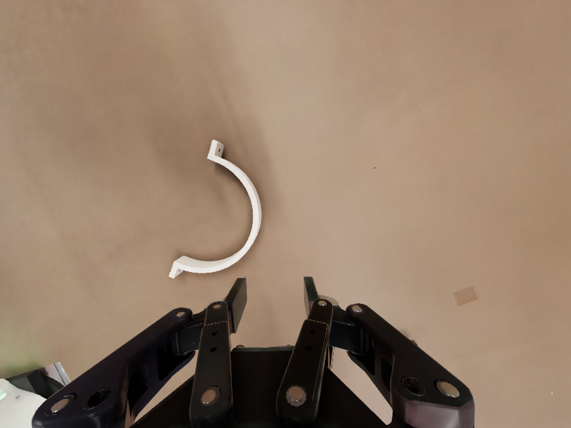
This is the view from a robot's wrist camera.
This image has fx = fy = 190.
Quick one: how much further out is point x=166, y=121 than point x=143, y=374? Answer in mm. roughly 172 millimetres
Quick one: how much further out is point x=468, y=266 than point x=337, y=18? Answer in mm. roughly 37 millimetres
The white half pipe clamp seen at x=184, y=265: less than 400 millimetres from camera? yep
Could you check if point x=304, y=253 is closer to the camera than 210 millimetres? nope
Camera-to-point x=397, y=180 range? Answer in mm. roughly 260 millimetres
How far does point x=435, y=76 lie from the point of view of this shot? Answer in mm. roughly 242 millimetres
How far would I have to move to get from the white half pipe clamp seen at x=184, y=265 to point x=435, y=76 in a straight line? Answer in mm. roughly 411 millimetres
